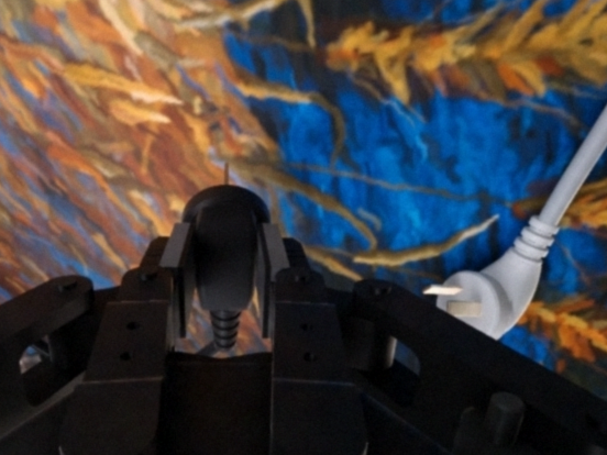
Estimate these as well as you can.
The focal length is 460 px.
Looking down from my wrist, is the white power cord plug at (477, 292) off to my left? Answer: no
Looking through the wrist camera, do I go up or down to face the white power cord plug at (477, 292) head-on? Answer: down
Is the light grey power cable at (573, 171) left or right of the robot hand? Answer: right
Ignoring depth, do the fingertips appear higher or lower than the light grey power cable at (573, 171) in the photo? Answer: lower
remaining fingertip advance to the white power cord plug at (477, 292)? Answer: 1.3 inches
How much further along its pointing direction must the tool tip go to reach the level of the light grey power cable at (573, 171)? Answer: 1.2 inches
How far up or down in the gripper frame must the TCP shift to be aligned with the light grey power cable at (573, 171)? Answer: up: 0.8 inches
